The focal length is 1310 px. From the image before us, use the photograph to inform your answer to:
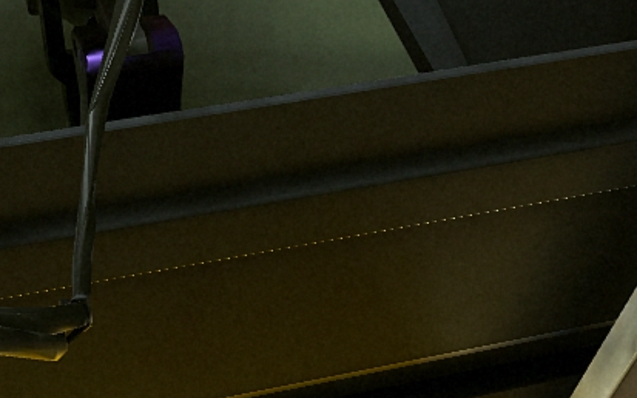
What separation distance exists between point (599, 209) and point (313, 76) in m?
0.138

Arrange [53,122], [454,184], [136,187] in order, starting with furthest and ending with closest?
[53,122]
[454,184]
[136,187]

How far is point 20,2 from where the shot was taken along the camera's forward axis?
540 mm

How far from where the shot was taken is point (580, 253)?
1.494 feet

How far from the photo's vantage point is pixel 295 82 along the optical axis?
1.702 feet

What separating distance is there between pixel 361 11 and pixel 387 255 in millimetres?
166

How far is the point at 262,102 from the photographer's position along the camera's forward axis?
337mm

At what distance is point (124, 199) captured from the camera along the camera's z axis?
0.351 metres

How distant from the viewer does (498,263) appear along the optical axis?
44.4 cm

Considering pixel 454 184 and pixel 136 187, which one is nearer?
pixel 136 187

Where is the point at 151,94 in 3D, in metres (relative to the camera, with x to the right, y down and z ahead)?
(-0.045, -0.028, 0.356)

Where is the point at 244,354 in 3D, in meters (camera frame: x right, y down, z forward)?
(-0.025, 0.052, 0.443)

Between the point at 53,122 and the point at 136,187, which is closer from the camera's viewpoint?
the point at 136,187

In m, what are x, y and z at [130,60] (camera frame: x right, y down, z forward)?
(-0.050, -0.037, 0.346)

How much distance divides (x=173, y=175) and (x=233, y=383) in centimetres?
13.0

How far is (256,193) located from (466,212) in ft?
0.233

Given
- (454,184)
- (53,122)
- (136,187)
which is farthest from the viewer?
(53,122)

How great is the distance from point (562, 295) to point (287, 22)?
6.35 inches

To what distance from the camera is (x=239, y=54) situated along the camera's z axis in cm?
52.8

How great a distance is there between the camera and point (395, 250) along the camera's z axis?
1.369ft

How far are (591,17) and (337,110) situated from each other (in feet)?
0.741

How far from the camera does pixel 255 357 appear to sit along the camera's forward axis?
44.7 cm
